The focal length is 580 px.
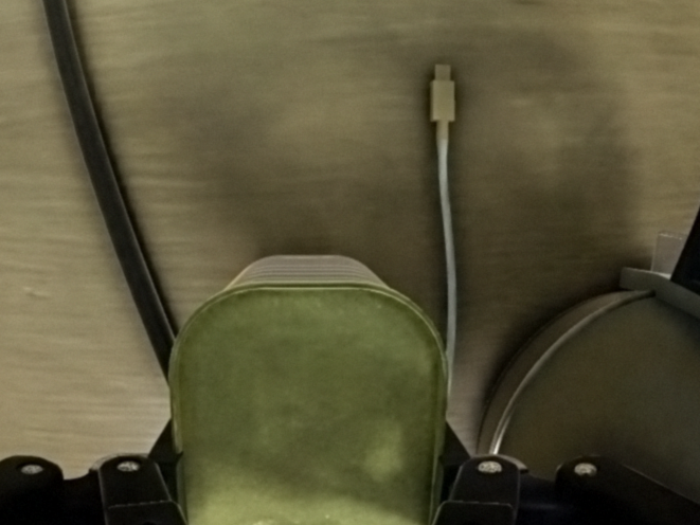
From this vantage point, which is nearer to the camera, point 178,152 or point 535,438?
point 535,438

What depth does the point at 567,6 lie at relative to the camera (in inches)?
8.97

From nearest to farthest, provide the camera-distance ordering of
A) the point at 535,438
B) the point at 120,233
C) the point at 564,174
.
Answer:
the point at 535,438 → the point at 120,233 → the point at 564,174

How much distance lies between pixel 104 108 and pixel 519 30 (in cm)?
18.0

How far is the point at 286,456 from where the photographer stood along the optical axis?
119 mm

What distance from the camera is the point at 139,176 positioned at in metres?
0.221

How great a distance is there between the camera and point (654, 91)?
23.5 centimetres

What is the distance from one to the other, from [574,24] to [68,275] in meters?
0.246

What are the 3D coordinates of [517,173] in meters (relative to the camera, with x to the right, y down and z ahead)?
(0.070, -0.036, 0.233)

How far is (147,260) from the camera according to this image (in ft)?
0.737

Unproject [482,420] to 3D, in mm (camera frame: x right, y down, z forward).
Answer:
(57, 68, 238)

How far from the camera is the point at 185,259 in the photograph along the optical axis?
0.226 metres

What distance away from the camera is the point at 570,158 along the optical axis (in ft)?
0.769

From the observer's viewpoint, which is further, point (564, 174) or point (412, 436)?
point (564, 174)

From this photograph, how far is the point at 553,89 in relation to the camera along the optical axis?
0.231m

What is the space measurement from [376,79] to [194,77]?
0.074 meters
